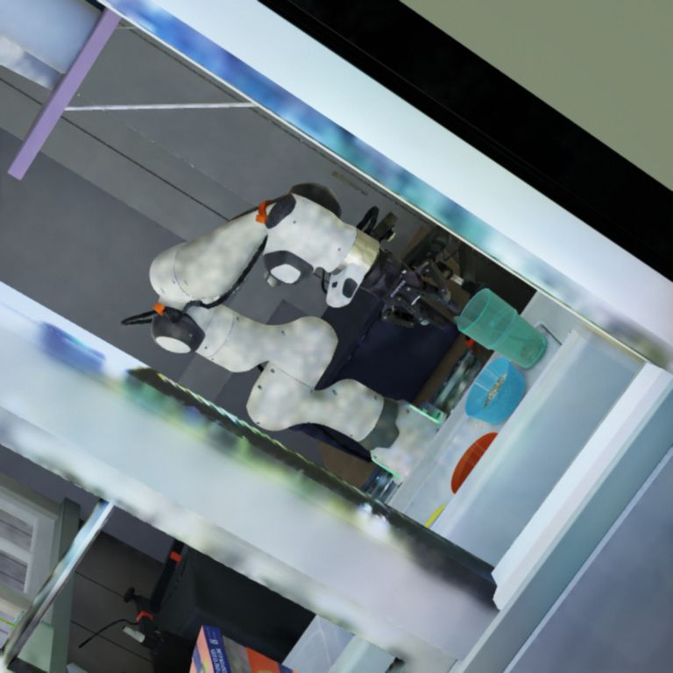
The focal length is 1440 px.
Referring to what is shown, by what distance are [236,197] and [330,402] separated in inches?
59.60

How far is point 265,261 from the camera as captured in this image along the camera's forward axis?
7.988 feet

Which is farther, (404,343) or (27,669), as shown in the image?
(404,343)

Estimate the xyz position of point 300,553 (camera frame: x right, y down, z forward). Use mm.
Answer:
(-43, 255, 1693)

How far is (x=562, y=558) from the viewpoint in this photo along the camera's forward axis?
172.2 cm

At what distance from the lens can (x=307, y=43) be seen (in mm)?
1499

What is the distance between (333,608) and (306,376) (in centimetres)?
124.5

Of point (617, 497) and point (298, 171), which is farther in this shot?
point (298, 171)

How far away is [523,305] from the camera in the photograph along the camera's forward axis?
422.8 centimetres

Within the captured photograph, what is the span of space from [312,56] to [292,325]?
1.48 metres

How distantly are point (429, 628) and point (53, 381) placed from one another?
54.4 cm

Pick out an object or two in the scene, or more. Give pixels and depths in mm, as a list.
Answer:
- green cup (509,332): 2425 mm
- blue bowl (506,399): 2410 mm

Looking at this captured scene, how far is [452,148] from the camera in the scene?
1.55 meters

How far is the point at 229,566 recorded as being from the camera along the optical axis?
169.8 centimetres

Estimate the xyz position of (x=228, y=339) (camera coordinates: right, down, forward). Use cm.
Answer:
(-21.5, 0.6, 286.1)

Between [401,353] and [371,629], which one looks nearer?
[371,629]

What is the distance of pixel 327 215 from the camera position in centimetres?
235.7

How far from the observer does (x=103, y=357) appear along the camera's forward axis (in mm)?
1609
